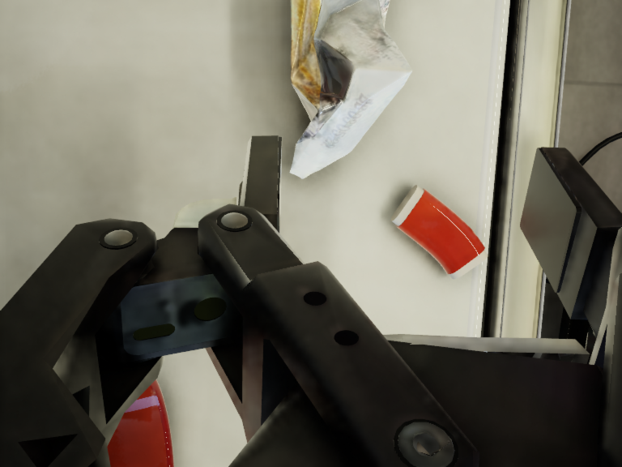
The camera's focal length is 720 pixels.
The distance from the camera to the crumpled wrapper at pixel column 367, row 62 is 20.0 cm.
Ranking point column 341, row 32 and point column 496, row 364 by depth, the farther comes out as point column 341, row 32.
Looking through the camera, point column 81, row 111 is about 23.7 cm away.
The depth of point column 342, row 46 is 20.6 cm.
